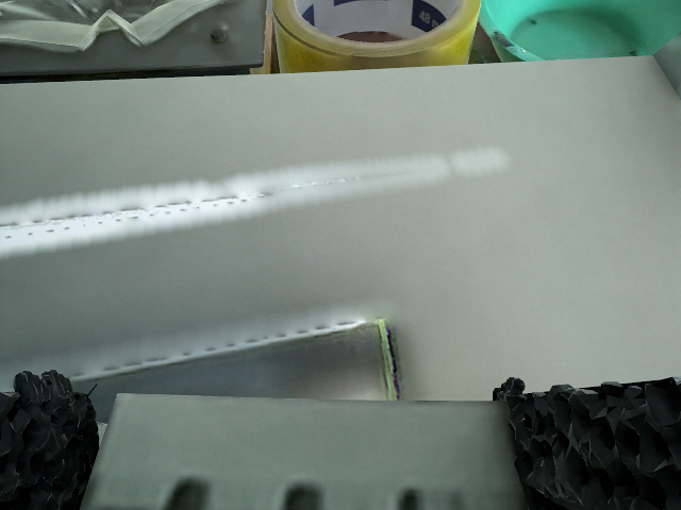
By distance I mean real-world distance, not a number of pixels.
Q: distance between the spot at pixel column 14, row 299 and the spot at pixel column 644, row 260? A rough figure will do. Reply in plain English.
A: Roughly 8 inches in a straight line.
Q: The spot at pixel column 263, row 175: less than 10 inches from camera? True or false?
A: true
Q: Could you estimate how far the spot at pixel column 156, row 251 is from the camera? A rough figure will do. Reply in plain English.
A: It's about 7 inches away.
